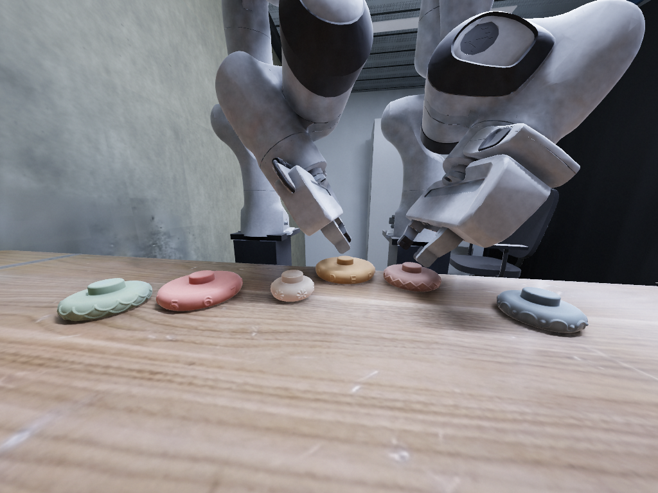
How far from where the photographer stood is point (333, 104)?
0.832 ft

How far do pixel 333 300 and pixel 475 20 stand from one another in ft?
1.11

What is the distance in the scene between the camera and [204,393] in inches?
4.43

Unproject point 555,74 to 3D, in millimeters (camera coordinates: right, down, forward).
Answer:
(217, -165, 184)

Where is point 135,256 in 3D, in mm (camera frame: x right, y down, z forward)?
(-732, 38, 727)

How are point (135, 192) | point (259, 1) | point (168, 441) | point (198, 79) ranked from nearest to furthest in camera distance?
1. point (168, 441)
2. point (259, 1)
3. point (135, 192)
4. point (198, 79)

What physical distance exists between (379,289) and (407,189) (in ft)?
1.31

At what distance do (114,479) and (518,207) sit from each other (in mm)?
285

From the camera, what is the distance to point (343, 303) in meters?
0.22

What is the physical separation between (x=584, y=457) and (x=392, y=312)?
126 mm

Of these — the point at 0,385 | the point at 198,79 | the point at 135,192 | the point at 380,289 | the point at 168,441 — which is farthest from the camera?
the point at 198,79

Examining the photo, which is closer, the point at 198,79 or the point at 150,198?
the point at 150,198

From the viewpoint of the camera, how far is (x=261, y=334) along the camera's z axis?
0.16m

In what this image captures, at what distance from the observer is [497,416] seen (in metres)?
0.10

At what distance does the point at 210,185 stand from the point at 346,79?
1.12 meters

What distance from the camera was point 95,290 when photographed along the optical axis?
0.19 meters

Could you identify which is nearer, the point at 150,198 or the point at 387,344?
the point at 387,344

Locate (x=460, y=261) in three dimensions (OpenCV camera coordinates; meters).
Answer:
(1.202, 0.138, 1.755)

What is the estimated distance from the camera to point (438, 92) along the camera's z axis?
0.765 feet

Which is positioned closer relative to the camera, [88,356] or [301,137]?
[88,356]

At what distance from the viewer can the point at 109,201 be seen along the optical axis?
2.121 ft

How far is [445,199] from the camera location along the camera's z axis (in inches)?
9.19

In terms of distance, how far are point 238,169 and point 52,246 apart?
3.165 feet
